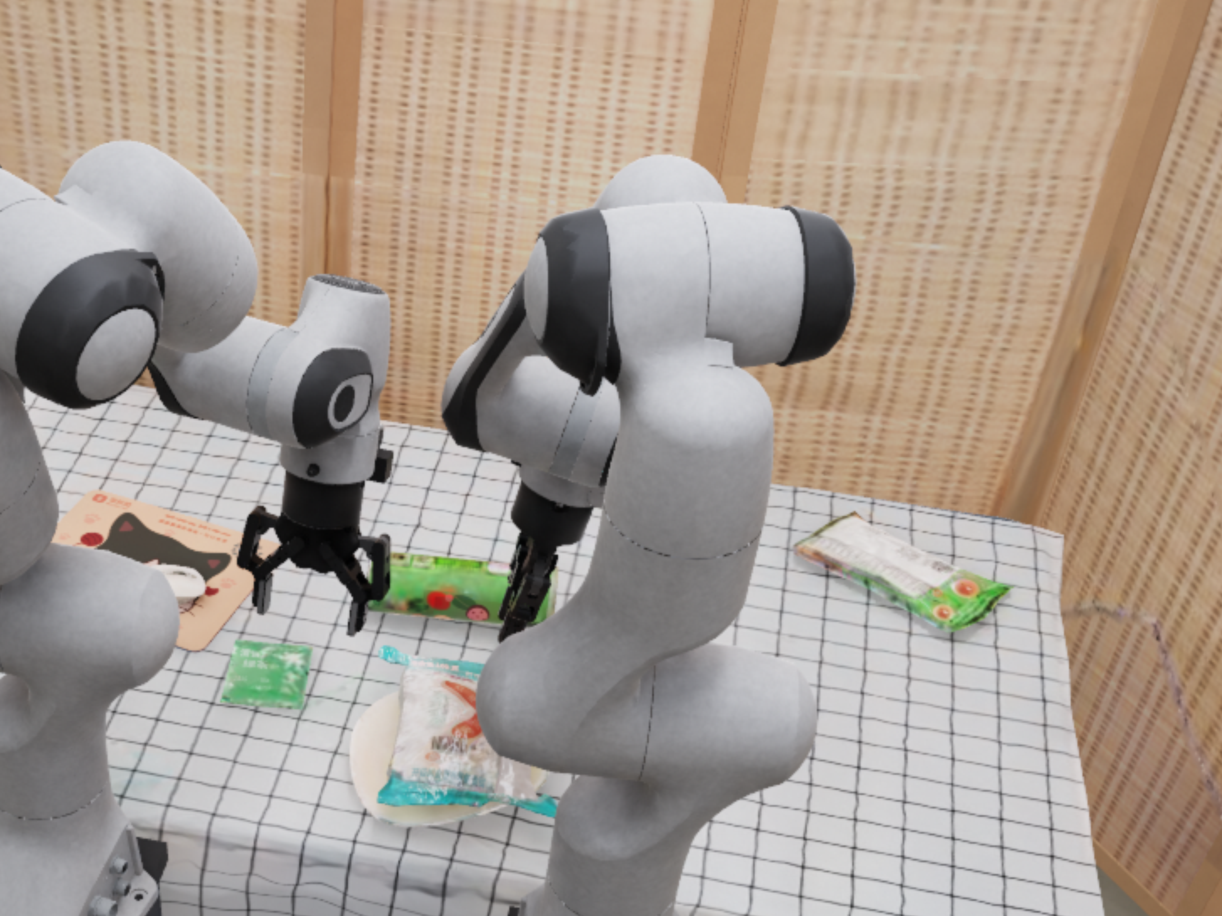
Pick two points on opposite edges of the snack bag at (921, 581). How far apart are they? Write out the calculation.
Physical size ≈ 21.5 cm
Opposite edges: (815, 531), (988, 613)
Apparent size = √((988 - 815)² + (613 - 531)²) = 191 px
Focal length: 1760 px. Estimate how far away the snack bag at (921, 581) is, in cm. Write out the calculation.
Depth = focal length × physical size / apparent size = 1760 × 21.5 / 191 = 198.1 cm
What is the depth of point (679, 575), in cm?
117.8
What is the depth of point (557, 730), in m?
1.30
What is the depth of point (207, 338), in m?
1.29
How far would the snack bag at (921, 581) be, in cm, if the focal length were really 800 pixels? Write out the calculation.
Depth = focal length × physical size / apparent size = 800 × 21.5 / 191 = 90.1 cm
